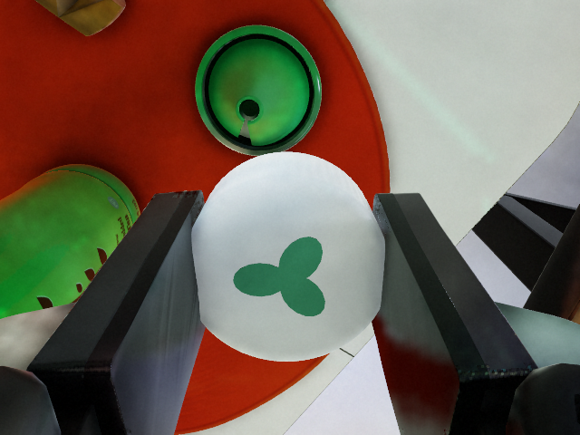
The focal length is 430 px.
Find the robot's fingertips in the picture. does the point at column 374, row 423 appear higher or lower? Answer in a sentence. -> The point at column 374, row 423 is lower in the picture.
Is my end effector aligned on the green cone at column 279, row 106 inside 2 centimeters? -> yes
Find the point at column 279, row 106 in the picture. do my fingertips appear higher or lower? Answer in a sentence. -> The fingertips are lower in the picture.
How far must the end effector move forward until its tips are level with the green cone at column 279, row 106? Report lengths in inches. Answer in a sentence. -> Depth-wise, along the approach, the green cone at column 279, row 106 lies in front of the fingers by 5.6 inches.
